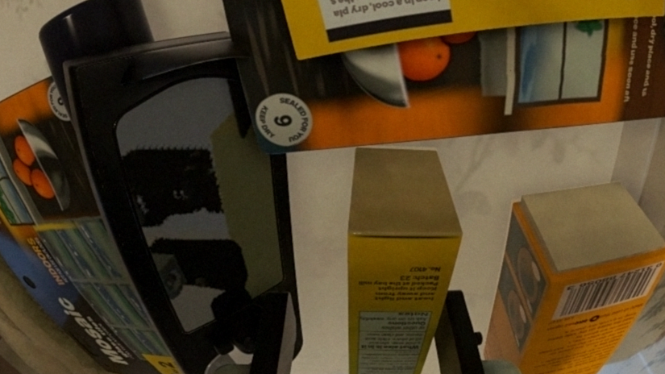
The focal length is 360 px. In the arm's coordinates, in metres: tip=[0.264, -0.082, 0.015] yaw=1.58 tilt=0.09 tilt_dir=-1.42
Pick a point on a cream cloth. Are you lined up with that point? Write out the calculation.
Cream cloth: at (27, 301)
Spot straight below the gripper: (368, 250)
Error right in the image ≈ -0.208 m
Error up in the image ≈ -0.054 m
Image right, in the arm's axes = (cos(yaw), sin(yaw)) = (cos(1.58), sin(1.58)) = (-0.009, 1.000)
Image up, in the arm's axes = (-sin(yaw), cos(yaw)) = (-1.000, -0.009)
Move = error right · image right + error up · image up = -0.208 · (-0.009, 1.000) + (-0.054) · (-1.000, -0.009) = (0.056, -0.208) m
Goal = tip + move = (0.264, -0.082) + (0.056, -0.208) = (0.320, -0.290) m
Length of the move = √(0.056² + (-0.208)²) = 0.215 m
Lined up (within 0.02 m)? 0.215 ≥ 0.02, so no
